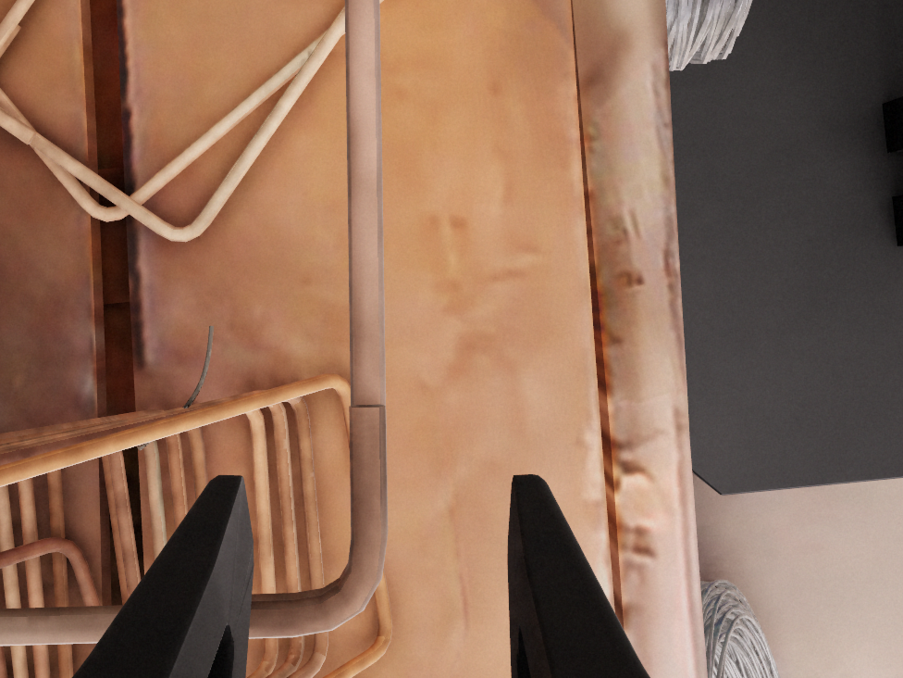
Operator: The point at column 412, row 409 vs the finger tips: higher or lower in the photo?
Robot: Higher.
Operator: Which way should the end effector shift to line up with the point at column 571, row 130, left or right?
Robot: right
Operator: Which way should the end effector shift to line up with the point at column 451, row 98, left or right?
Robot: right
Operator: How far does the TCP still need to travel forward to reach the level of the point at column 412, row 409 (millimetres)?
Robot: 208
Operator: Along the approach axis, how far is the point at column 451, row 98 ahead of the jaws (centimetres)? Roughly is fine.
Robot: 28
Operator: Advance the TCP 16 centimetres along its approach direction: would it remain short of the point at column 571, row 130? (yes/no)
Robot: Yes.
